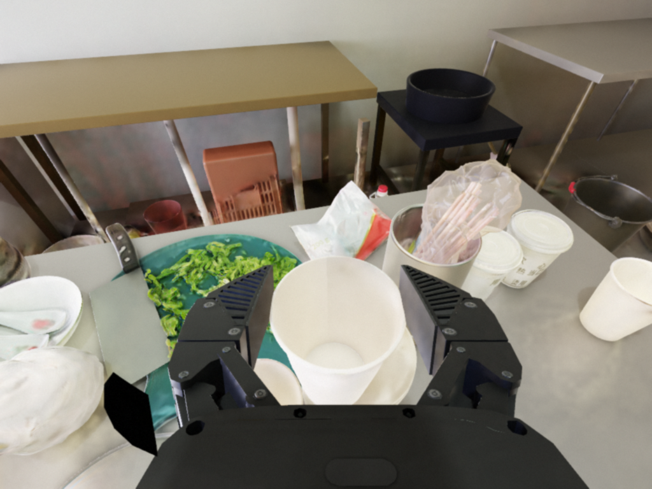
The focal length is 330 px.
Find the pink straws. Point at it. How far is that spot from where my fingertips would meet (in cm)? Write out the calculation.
Where the fingertips would meet: pixel (336, 279), depth ≈ 20.8 cm
Pink straws: pixel (458, 212), depth ≈ 32.7 cm
Forward = object depth - fingertip depth = 32.7 - 20.8 = 11.9 cm
Right of the fingertips ≈ 12.7 cm
Down from the fingertips ≈ -5.4 cm
Total distance = sqrt(forward^2 + right^2 + down^2) = sqrt(11.9^2 + 12.7^2 + (-5.4)^2) = 18.2 cm
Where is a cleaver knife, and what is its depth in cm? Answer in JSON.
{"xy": [120, 337], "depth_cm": 43.4}
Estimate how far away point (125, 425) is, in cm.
1.5
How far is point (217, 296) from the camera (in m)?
0.158
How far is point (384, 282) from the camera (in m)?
0.208
